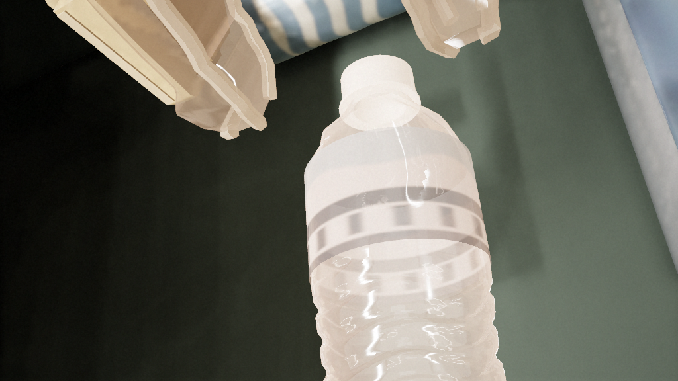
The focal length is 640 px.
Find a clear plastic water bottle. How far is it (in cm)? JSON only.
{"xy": [379, 290], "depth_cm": 18.5}
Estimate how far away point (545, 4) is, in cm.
27.0
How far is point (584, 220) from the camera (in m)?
0.226
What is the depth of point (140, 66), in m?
0.133
